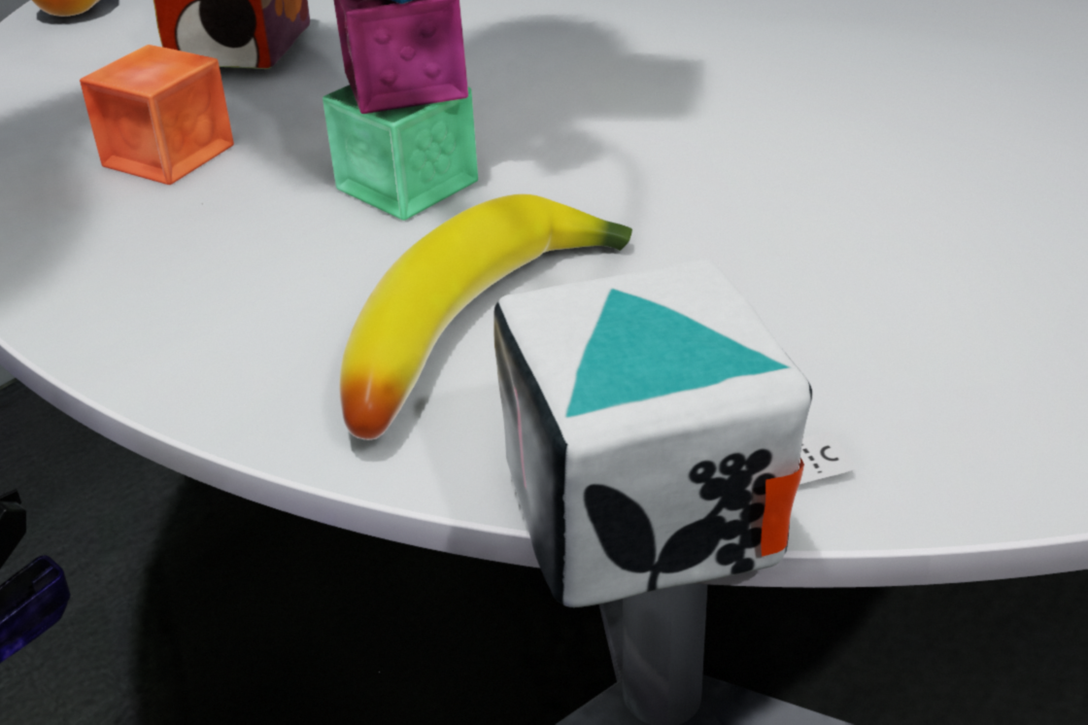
Estimate the orange block at (164, 110)'s real width, not how big it looks in the image.
Approx. 7.5 centimeters.
Tell me the distance from the viewpoint to the orange block at (164, 110).
Approx. 63.3 centimeters.
What's the camera's distance to the yellow banana?
Approx. 43.7 centimeters.
